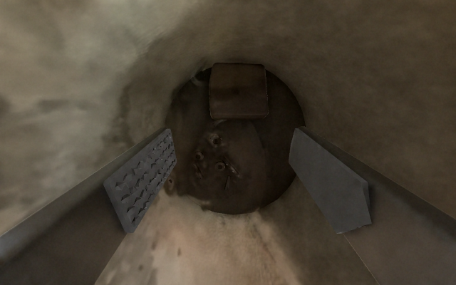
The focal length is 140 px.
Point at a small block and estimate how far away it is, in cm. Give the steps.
Pixel: (229, 99)
Edges: (208, 91), (267, 91)
Size in the image = 267 - 208 = 59 px
Actual size ≈ 6.1 cm
Distance = focal length × actual size / size in the image = 140 × 6.1 / 59 = 14.5 cm
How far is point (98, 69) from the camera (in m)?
0.065
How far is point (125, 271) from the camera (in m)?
0.090
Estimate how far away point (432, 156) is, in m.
0.061
